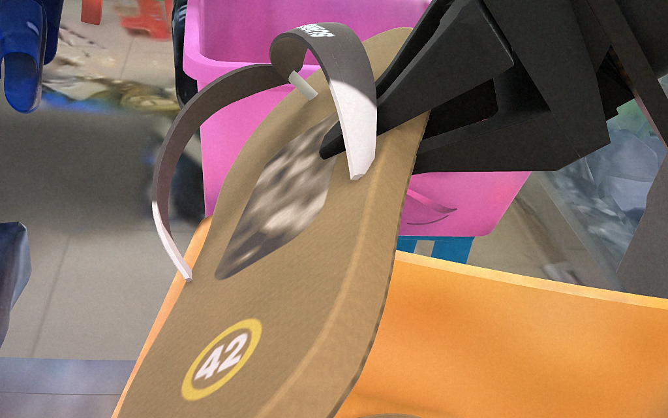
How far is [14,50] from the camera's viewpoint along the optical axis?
131.9cm

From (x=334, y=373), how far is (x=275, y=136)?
184mm

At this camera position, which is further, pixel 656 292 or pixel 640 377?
pixel 656 292

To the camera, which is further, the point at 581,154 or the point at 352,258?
the point at 581,154

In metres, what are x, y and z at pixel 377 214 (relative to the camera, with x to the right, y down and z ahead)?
(0.011, 0.001, 0.187)

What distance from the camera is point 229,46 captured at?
3.873ft

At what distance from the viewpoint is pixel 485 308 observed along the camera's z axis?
0.366 meters

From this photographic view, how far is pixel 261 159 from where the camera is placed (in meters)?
0.301

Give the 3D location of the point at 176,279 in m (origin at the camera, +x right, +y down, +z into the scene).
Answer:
(-0.073, 0.033, 0.326)

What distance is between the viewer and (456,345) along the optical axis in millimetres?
373

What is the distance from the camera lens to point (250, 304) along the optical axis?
186 mm

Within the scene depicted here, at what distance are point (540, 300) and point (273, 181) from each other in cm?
17.3

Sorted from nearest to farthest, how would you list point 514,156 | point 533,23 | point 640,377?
point 533,23
point 514,156
point 640,377

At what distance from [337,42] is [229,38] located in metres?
0.989

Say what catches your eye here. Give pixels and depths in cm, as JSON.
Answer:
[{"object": "brown flip flop", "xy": [263, 281], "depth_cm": 19.2}]

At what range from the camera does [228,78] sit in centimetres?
28.6

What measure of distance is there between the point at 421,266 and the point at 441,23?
0.597 ft

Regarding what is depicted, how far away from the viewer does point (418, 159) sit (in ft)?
0.746
